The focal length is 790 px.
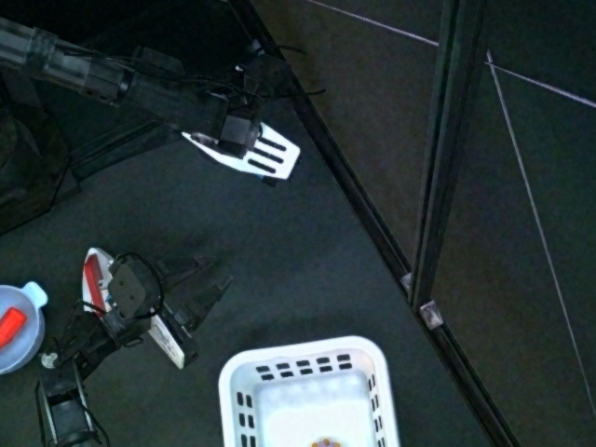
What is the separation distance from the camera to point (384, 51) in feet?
2.130

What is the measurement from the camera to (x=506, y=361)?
79.8cm

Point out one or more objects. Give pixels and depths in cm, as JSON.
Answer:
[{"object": "white basket", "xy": [279, 410], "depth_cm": 102.2}]

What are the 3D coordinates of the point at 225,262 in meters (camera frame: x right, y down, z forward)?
(-0.100, 0.054, 1.101)

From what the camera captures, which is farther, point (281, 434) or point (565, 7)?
point (281, 434)

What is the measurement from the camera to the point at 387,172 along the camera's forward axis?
876mm

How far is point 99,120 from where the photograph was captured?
119.5cm

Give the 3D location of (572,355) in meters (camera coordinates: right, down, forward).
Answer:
(0.203, 0.097, 0.585)

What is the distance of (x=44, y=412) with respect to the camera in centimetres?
105.9

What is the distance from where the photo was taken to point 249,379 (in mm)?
991

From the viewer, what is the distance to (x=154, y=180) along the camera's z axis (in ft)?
3.780

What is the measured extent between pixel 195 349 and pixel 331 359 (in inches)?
6.88

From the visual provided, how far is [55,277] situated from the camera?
1.120 m

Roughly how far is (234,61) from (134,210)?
0.274m

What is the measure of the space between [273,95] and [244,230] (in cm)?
23.6

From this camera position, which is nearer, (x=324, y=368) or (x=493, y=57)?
(x=493, y=57)

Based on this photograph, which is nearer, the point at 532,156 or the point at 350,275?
the point at 532,156

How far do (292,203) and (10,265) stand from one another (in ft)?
1.359
